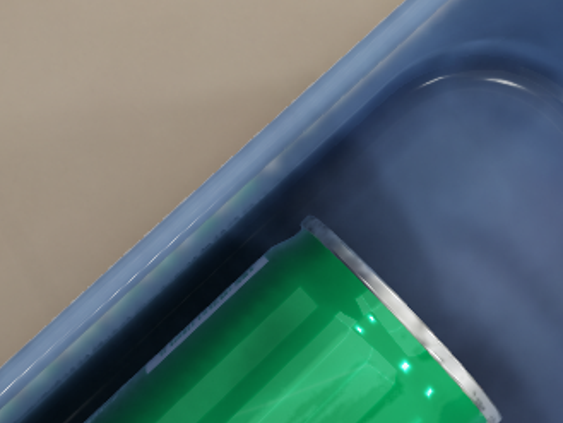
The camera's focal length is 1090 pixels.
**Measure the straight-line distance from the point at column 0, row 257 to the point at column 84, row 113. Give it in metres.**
0.034 m

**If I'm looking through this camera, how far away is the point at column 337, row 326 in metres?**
0.180 m

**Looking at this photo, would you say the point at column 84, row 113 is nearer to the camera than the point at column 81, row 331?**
No

